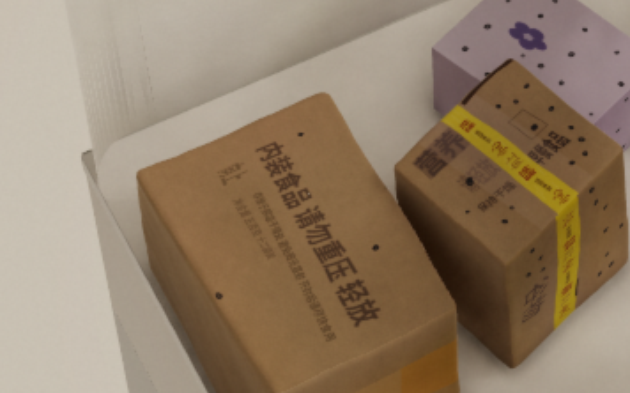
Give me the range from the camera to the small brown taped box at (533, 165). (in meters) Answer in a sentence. By my estimate, the small brown taped box at (533, 165) is 3.47 m from the camera.
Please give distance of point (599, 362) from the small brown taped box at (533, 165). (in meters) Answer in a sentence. The Euclidean distance from point (599, 362) to the small brown taped box at (533, 165) measures 0.18 m.
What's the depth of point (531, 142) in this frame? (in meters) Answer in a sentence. Point (531, 142) has a depth from the camera of 3.48 m.
